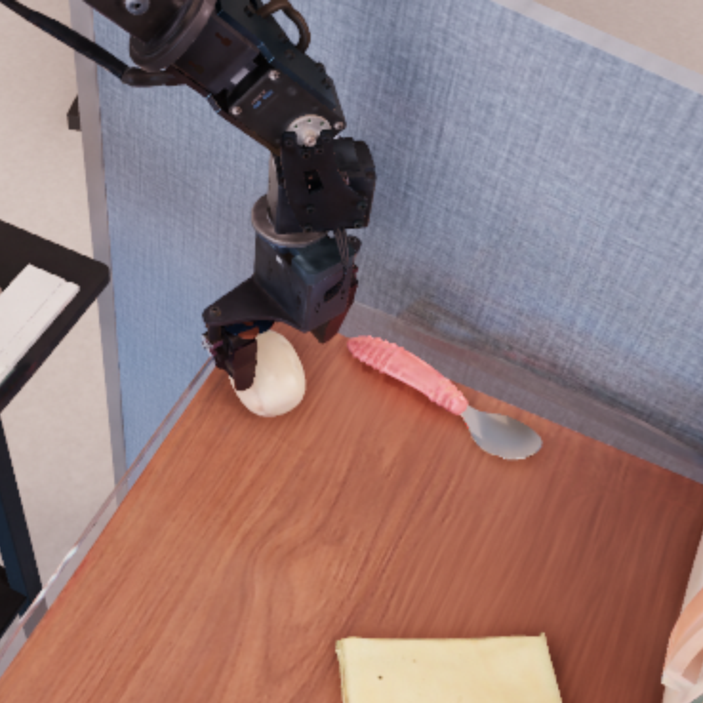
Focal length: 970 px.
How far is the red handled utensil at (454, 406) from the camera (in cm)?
57.8
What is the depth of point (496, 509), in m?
0.548
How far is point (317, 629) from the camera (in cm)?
50.0
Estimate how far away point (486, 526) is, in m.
0.541
